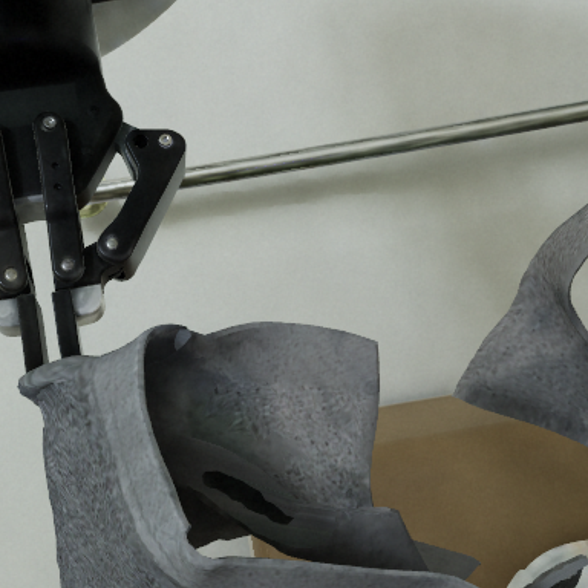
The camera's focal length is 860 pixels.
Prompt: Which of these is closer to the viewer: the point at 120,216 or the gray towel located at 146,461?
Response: gray towel located at 146,461

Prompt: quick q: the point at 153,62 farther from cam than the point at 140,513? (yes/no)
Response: Yes.

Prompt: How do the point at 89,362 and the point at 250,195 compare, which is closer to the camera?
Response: point at 89,362

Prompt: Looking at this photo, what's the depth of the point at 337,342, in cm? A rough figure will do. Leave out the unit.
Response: 33

